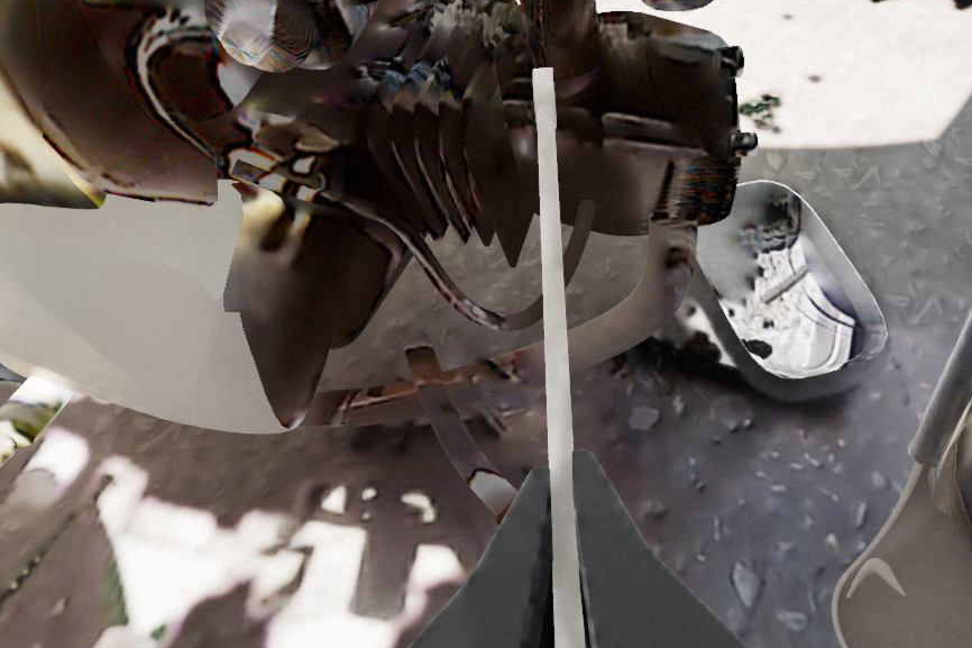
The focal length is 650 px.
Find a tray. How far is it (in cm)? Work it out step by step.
Location: (787, 272)
Edge pixels: (729, 321), (840, 247)
Size in pixels = sqrt((840 - 729)^2 + (321 - 247)^2) = 133 px
Real size: about 13.6 cm
Depth = focal length * real size / size in pixels = 650 * 13.6 / 133 = 66.5 cm
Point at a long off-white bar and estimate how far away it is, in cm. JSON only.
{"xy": [551, 227], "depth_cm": 13.5}
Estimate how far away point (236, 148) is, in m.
0.276
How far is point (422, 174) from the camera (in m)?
0.291
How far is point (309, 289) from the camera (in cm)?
29.5
